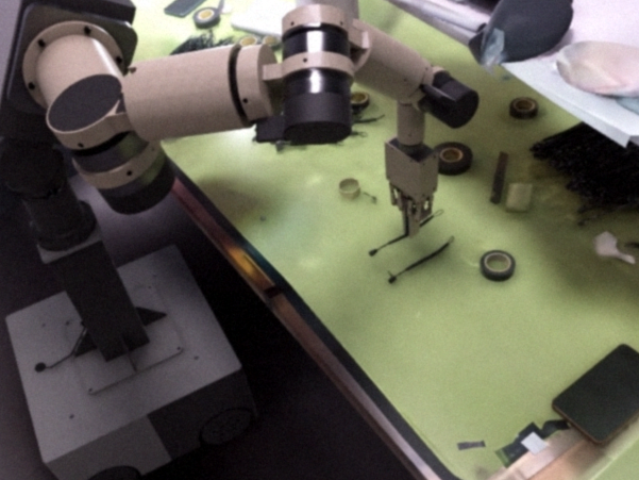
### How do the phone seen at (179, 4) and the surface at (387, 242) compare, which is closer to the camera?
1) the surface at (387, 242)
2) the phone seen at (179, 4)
1

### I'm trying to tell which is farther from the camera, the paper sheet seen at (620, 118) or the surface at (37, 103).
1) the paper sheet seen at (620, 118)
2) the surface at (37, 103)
2

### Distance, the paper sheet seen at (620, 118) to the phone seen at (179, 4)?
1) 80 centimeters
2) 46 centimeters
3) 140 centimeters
3

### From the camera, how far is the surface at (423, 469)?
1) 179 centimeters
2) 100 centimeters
2

